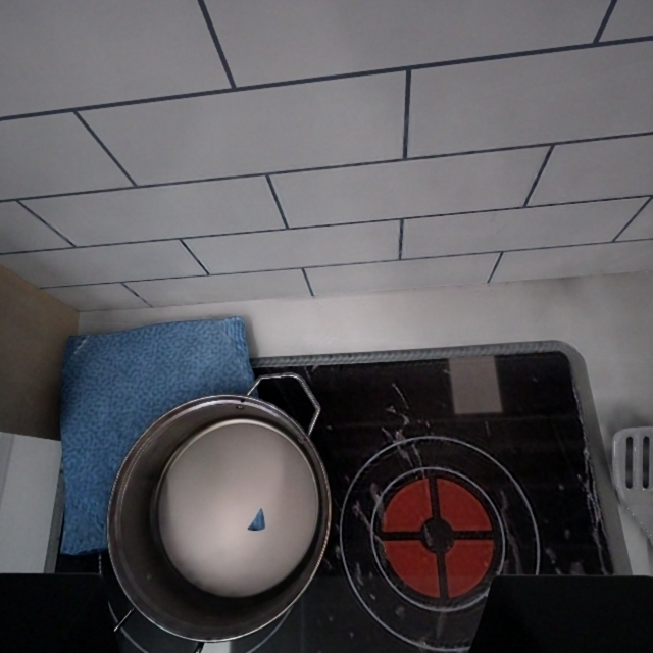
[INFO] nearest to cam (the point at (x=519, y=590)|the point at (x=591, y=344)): The point at (x=519, y=590).
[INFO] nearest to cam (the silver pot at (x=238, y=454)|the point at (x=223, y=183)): The point at (x=223, y=183).
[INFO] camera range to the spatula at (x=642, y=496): 213 mm.
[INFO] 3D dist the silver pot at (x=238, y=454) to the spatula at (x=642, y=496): 191 mm.
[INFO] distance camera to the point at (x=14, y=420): 228 mm.
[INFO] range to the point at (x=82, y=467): 244 mm.
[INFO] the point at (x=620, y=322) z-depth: 245 mm.
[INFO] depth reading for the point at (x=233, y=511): 228 mm.
